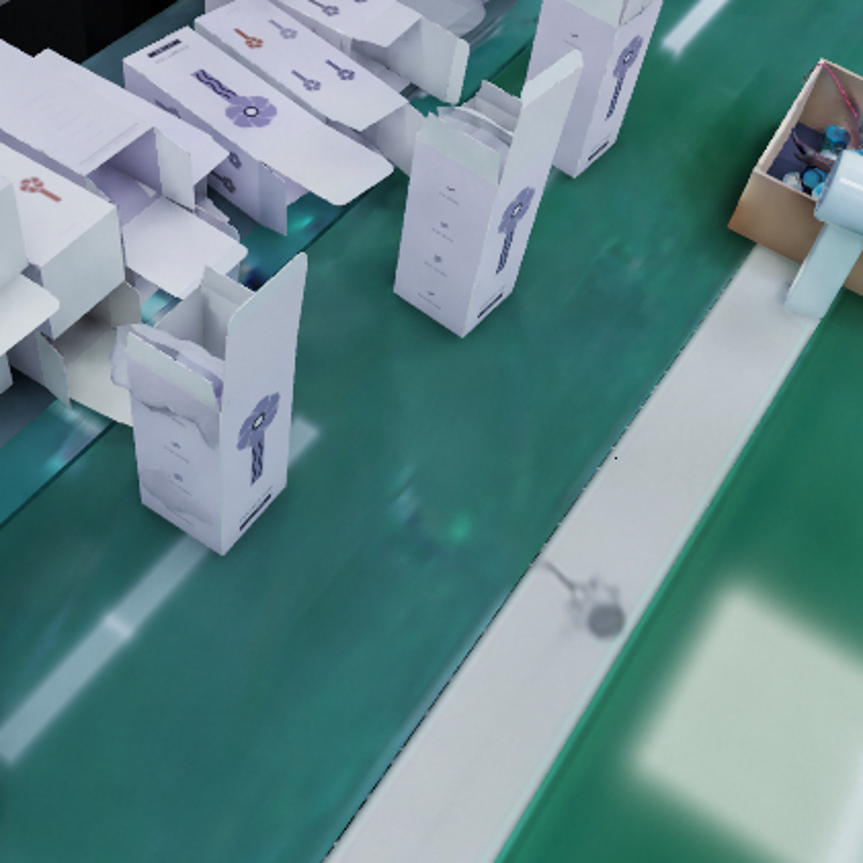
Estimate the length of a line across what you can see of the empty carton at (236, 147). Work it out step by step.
True size: about 9.6 cm
Edges: (211, 186), (275, 90)
Apparent size = sqrt((275 - 211)^2 + (186 - 90)^2) = 115 px
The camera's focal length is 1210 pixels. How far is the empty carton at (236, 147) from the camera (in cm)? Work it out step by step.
Distance from the camera = focal length * true size / apparent size = 1210 * 9.6 / 115 = 101.0 cm
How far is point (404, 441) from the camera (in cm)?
89.2
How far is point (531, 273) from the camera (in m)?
1.018
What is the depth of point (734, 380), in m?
0.970
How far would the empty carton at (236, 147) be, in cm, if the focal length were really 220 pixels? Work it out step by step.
Distance from the camera = focal length * true size / apparent size = 220 * 9.6 / 115 = 18.4 cm
